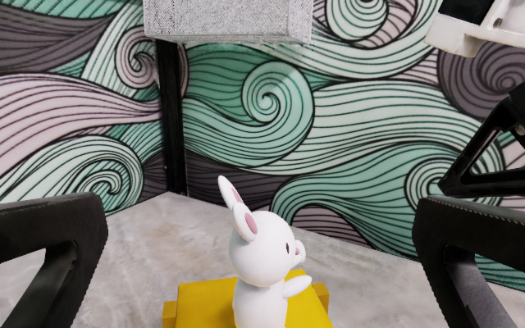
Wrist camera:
State the lateral offset of the spot at pixel <329, 265> with respect to the gripper tips. -> right 8.4cm
what's the forward distance to the spot at pixel <329, 265> from the fingertips along the gripper's axis -> 25.6cm
The spot at pixel <294, 291>: does the gripper go up or down in its camera picture to point straight at it? -> down
Tell me the along-axis distance from the gripper's tips to the spot at pixel <294, 291>. -> 5.9cm
you're the gripper. is the spot at pixel <395, 198> less than 87cm from your fingertips? Yes or no? -> yes
Is the spot at pixel <329, 265> higher or lower than the gripper's aim point in the wrist camera, and by what distance? -> down 22.9cm
